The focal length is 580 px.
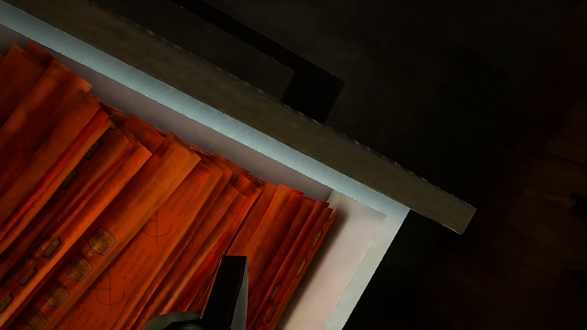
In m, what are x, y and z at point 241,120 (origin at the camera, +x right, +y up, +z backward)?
(-0.029, 0.025, -0.325)

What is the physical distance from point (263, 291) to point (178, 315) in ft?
1.097

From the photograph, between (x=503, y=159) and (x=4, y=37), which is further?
(x=503, y=159)

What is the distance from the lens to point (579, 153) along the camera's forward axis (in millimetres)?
956

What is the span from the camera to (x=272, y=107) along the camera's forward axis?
32.7 cm

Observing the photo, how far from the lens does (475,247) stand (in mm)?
1088

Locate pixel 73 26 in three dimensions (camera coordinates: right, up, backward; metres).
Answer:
(-0.111, 0.070, -0.294)

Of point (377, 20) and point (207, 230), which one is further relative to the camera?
point (377, 20)

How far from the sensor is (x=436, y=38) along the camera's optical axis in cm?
120.7

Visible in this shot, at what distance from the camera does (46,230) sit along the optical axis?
393 millimetres

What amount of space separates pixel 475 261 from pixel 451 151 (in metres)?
0.293

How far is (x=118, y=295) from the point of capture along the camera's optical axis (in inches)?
16.51

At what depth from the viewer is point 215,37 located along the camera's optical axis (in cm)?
110.7

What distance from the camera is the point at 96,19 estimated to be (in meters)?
0.296

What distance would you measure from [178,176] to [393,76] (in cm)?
86.7

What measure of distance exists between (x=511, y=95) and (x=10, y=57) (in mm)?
1116

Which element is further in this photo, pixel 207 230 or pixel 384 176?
pixel 207 230
